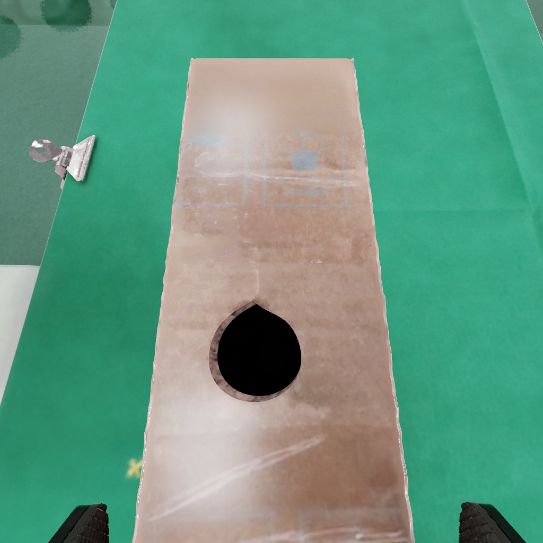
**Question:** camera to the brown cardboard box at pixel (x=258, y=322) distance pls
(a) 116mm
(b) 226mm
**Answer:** (a) 116mm

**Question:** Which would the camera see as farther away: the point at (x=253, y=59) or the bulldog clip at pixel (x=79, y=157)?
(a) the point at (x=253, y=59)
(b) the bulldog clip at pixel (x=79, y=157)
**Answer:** (b) the bulldog clip at pixel (x=79, y=157)

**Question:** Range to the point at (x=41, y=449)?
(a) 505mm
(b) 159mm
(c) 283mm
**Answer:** (c) 283mm

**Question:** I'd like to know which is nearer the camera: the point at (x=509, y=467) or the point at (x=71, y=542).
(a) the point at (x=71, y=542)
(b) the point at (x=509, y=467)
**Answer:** (a) the point at (x=71, y=542)

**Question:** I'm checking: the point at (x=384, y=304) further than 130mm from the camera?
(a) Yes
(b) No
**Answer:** (b) No

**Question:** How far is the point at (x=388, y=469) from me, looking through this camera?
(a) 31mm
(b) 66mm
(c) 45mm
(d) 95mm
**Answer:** (b) 66mm

